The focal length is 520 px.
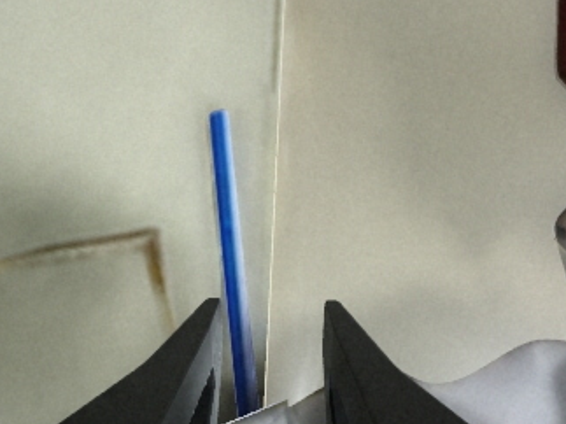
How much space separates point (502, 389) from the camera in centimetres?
13.0

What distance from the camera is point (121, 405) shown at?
68 millimetres

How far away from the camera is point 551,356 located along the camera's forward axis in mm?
134

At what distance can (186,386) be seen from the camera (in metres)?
0.078

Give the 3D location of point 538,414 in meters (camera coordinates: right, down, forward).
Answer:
(0.059, 0.046, 0.127)

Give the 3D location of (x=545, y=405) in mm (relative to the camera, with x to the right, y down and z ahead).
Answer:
(61, 45, 128)

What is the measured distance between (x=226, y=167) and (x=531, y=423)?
102 millimetres

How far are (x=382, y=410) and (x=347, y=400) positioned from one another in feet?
0.052

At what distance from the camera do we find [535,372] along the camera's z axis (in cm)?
13.3

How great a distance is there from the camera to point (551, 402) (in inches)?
5.05

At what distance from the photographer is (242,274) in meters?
0.153

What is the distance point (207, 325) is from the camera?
0.317 feet

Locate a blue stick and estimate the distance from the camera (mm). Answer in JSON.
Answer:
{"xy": [247, 398], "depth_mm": 149}
